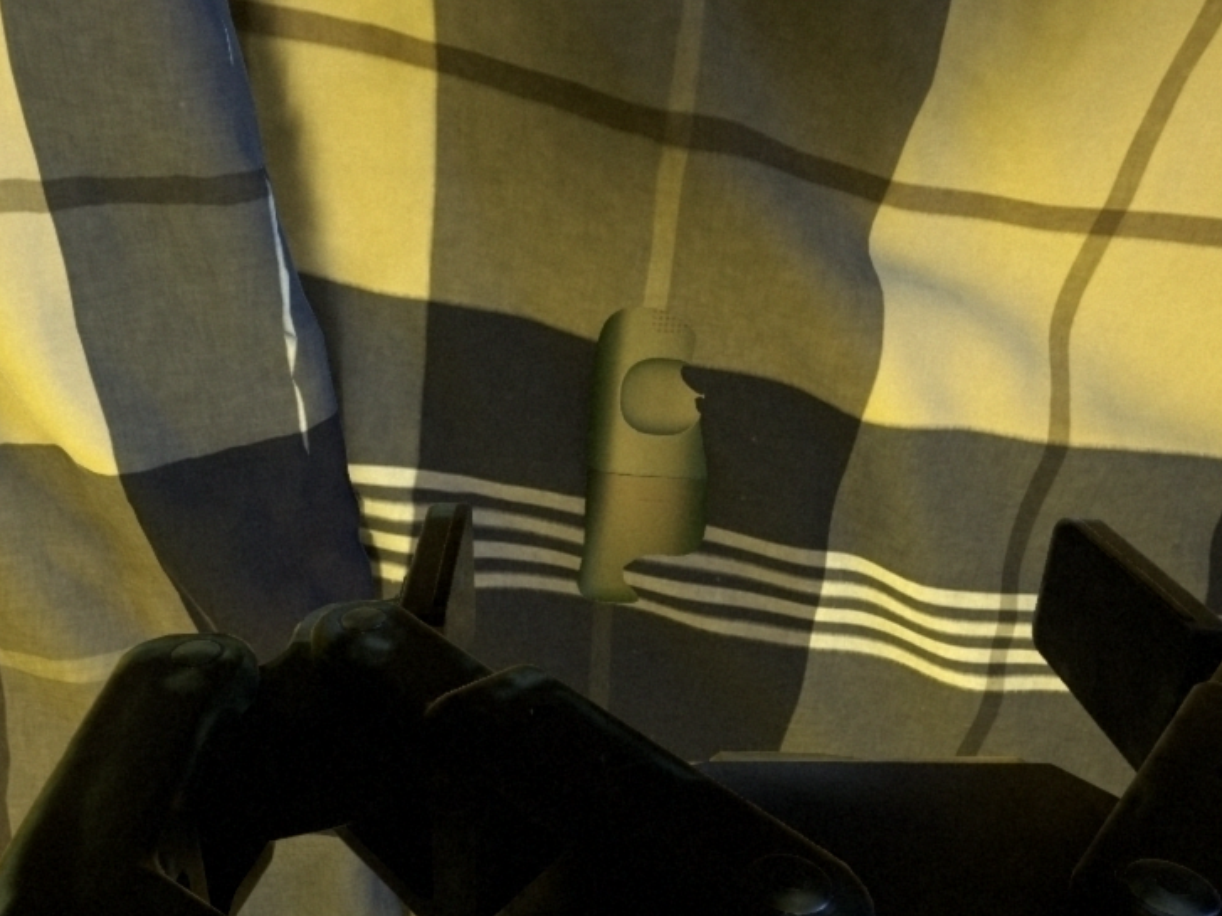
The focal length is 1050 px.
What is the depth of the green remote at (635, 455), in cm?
36.8
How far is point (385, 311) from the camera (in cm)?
35.4
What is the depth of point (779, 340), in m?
0.340
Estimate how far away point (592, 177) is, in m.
0.320
